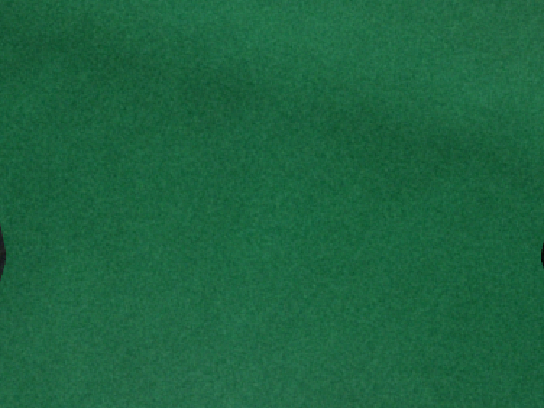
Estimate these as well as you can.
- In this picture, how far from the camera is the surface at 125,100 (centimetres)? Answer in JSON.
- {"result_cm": 69.7}
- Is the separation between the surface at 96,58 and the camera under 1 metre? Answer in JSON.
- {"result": true}
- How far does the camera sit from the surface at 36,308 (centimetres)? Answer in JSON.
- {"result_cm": 59.6}
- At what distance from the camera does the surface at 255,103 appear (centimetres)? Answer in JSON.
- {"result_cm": 72.7}
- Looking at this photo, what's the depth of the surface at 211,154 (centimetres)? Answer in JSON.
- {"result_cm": 69.2}
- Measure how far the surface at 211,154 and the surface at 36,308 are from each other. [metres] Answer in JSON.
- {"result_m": 0.221}
